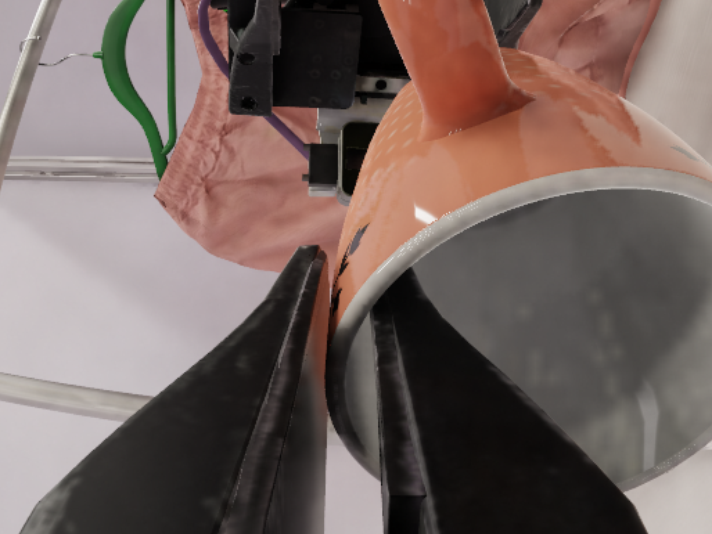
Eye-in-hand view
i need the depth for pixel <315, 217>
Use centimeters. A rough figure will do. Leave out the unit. 57
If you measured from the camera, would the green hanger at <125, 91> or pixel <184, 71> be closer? green hanger at <125, 91>
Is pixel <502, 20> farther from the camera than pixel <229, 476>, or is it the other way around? pixel <502, 20>
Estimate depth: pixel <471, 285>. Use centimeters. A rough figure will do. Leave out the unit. 17
